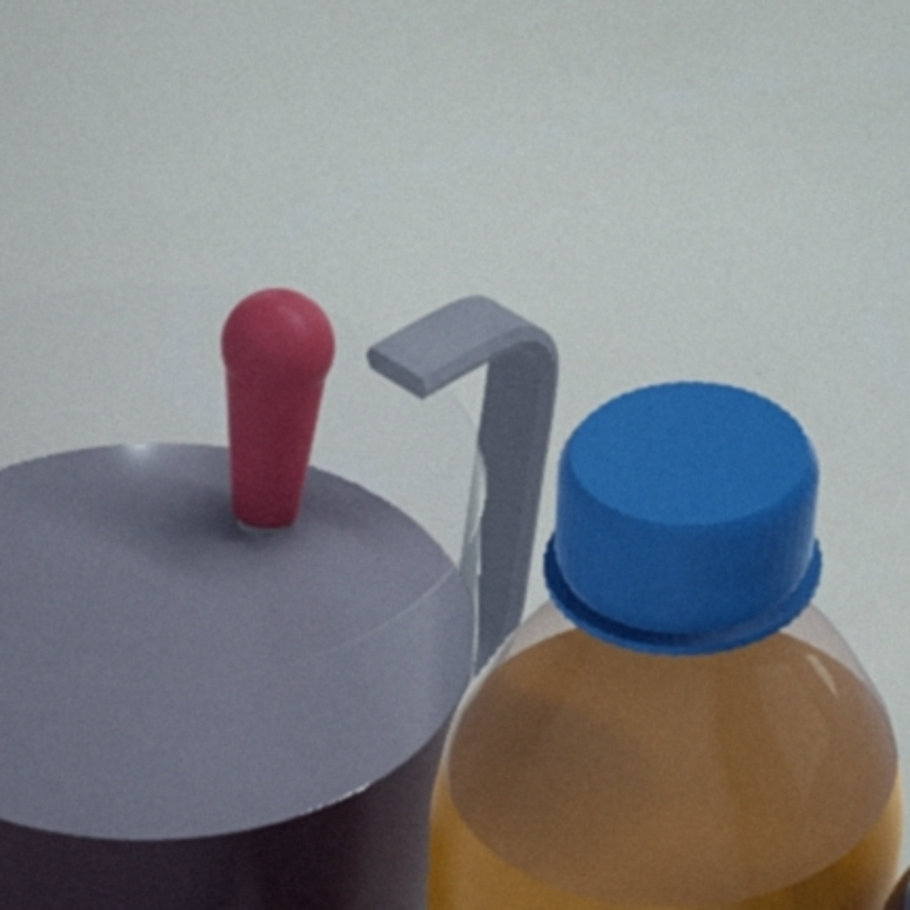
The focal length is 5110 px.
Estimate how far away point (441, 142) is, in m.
0.98
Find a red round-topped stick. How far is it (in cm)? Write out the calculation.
Pixel: (268, 367)
Edges: (278, 289), (278, 534)
Size in the image = 534 - 289 = 245 px
Physical size ~ 3.8 cm
Depth = focal length * physical size / size in the image = 5110 * 3.8 / 245 = 79.3 cm
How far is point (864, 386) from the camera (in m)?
0.92
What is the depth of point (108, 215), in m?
0.95
